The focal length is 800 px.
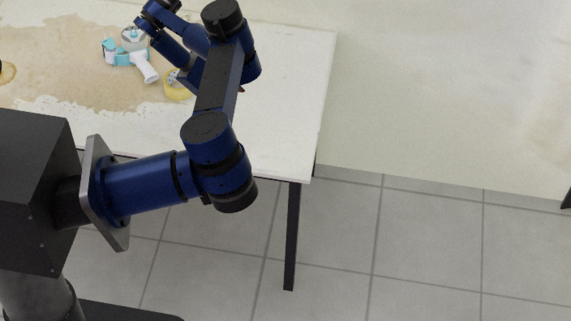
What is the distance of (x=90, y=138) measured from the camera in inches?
54.20

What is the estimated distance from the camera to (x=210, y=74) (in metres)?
1.41

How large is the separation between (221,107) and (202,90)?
0.225 ft

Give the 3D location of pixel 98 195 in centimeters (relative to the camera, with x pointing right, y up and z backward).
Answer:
(-31.0, -5.8, -133.2)

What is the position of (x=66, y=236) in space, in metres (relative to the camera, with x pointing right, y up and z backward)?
(-0.397, -0.138, -1.459)

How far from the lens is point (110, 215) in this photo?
1.35 m

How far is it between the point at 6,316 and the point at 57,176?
55.4 cm

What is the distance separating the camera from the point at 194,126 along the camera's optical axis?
1.31 meters

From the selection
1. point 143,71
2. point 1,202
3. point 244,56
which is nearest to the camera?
point 1,202

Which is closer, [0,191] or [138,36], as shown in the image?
[0,191]

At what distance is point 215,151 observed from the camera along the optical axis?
1.29m

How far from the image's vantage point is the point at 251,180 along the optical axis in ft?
4.50

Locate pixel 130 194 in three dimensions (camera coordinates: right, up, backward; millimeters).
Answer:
(-258, -58, -1344)

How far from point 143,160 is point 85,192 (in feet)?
0.38

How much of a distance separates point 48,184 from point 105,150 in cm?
12.5

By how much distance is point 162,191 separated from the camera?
1338 mm

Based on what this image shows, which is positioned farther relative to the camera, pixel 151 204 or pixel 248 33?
pixel 248 33

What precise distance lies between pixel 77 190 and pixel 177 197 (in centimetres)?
17.2

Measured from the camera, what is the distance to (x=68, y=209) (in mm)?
1364

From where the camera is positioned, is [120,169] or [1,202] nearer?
[1,202]

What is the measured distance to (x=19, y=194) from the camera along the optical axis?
50.00 inches

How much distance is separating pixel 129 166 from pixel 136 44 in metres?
1.26

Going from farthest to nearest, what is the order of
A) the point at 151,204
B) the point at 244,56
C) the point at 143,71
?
the point at 143,71 → the point at 244,56 → the point at 151,204
